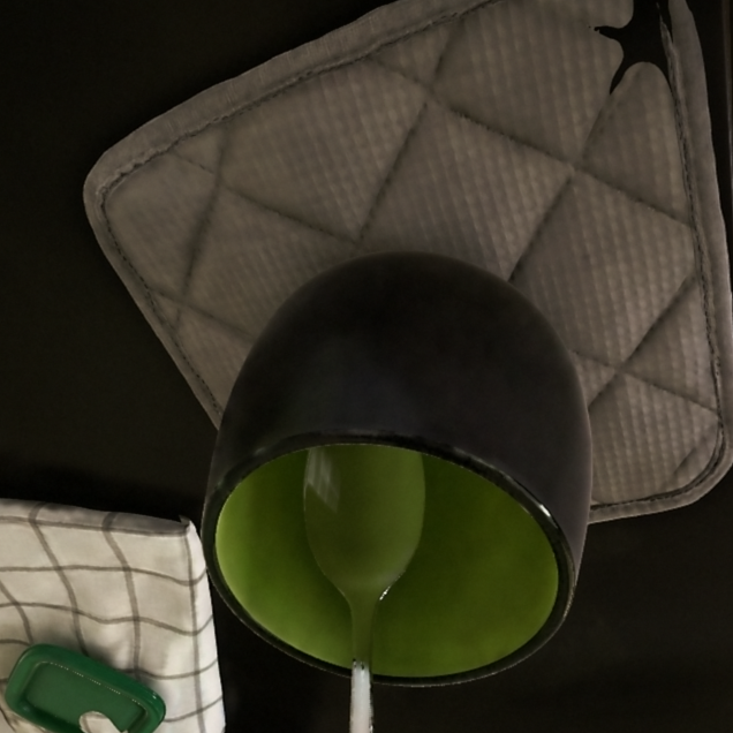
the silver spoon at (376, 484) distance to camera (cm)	18.8
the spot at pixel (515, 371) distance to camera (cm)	14.5
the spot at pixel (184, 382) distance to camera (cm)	27.5
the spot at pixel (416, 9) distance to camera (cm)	18.4
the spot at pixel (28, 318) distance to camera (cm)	27.1
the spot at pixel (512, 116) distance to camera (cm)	19.7
